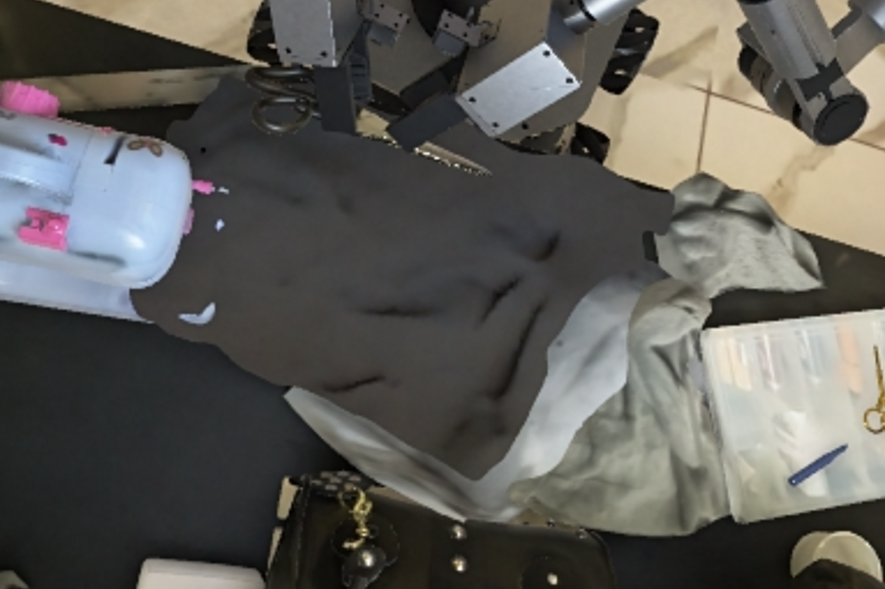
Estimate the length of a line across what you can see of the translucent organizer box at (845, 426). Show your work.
Actual size ≈ 18.4 cm
Opposite edges: (826, 316), (859, 500)
Apparent size = sqrt((859 - 826)^2 + (500 - 316)^2) = 187 px
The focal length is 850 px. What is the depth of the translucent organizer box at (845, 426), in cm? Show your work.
Depth = focal length * actual size / apparent size = 850 * 18.4 / 187 = 83.6 cm
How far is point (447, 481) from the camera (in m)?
0.783
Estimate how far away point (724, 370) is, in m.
0.858
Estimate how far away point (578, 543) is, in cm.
72.6
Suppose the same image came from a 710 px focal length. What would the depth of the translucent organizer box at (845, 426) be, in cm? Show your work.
Depth = focal length * actual size / apparent size = 710 * 18.4 / 187 = 69.9 cm
